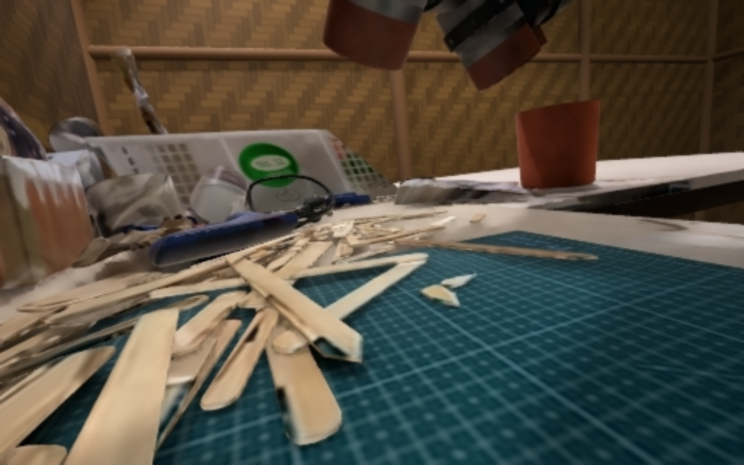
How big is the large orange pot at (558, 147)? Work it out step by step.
Actual span: about 10.9 cm
Edges: (557, 104), (563, 187)
Span in pixels = sqrt((563 - 557)^2 + (187 - 104)^2) = 83 px
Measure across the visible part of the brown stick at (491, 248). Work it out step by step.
Actual span: about 11.1 cm
Edges: (396, 239), (598, 258)
Span in pixels = sqrt((598 - 396)^2 + (258 - 239)^2) = 203 px
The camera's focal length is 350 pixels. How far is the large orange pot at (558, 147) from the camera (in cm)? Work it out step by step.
Distance from the camera = focal length * actual span / span in pixels = 350 * 10.9 / 83 = 46.0 cm
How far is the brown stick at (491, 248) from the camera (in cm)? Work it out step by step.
Distance from the camera = focal length * actual span / span in pixels = 350 * 11.1 / 203 = 19.1 cm
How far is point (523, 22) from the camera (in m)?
0.415
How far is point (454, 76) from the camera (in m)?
1.640
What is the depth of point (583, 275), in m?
0.134
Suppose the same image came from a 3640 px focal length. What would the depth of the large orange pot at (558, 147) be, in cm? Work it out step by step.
Distance from the camera = focal length * actual span / span in pixels = 3640 * 10.9 / 83 = 478.0 cm
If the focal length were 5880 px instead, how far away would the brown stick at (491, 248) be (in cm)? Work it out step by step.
Distance from the camera = focal length * actual span / span in pixels = 5880 * 11.1 / 203 = 321.5 cm
